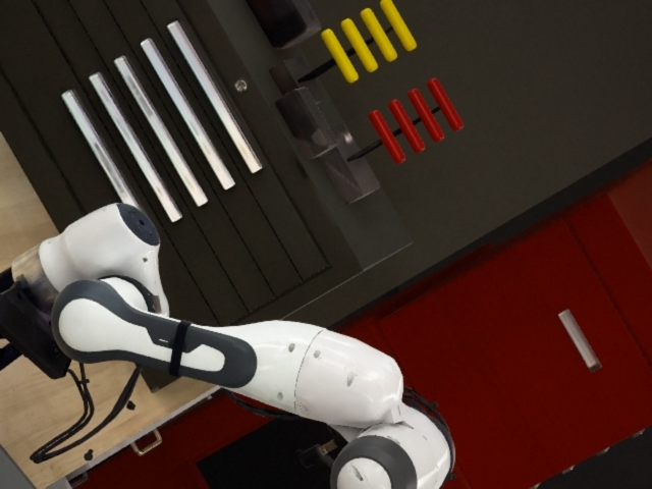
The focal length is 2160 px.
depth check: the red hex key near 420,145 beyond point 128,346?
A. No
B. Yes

B

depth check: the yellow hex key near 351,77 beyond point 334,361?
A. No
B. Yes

B

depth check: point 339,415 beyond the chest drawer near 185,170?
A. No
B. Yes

A

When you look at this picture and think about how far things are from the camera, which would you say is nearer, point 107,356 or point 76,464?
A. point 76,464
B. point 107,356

B

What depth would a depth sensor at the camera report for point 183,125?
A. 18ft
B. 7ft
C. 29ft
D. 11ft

D

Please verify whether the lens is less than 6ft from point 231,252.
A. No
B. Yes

A

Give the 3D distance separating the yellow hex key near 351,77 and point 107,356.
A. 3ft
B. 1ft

A

